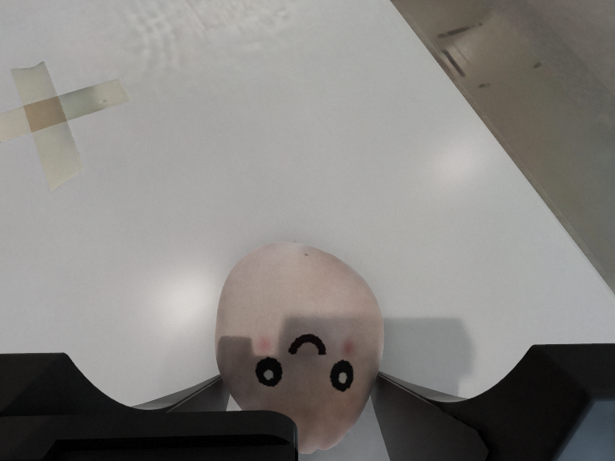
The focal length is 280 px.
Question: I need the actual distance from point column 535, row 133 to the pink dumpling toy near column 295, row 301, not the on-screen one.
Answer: About 1.530 metres

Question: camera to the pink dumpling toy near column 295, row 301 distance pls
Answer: About 0.118 metres

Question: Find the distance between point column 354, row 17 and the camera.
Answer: About 0.268 metres

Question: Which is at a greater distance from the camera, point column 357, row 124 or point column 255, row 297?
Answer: Point column 357, row 124

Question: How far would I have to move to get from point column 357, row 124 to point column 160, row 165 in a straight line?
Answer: About 0.160 metres

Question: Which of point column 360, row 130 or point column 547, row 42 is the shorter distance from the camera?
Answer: Point column 360, row 130

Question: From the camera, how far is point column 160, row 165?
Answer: About 0.206 metres

